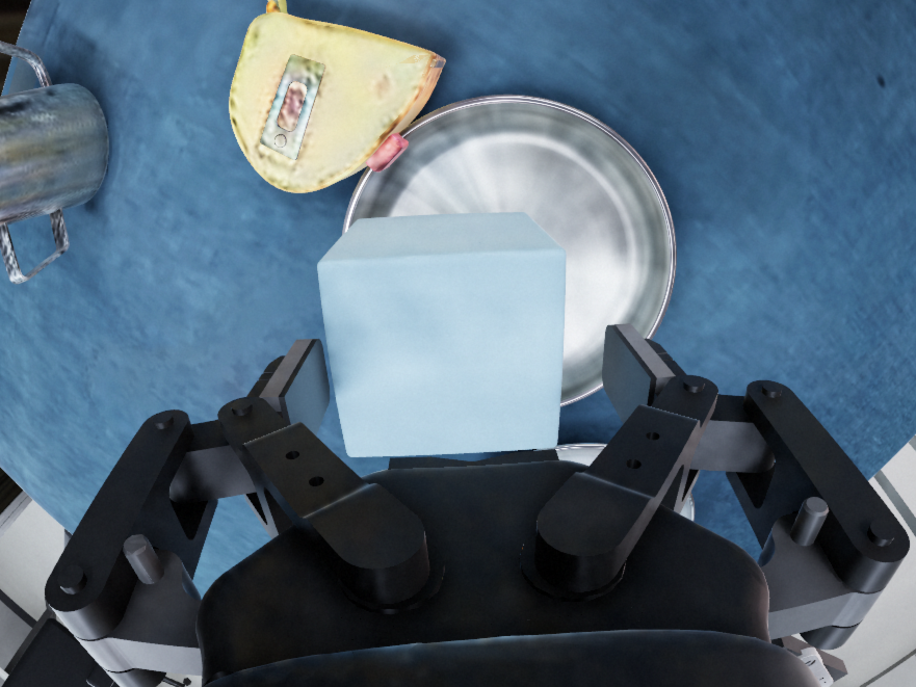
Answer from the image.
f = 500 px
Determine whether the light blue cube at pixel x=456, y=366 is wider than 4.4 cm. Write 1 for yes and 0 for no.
1
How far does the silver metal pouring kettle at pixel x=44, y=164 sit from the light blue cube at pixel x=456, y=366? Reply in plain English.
I'd say 20.8 cm.
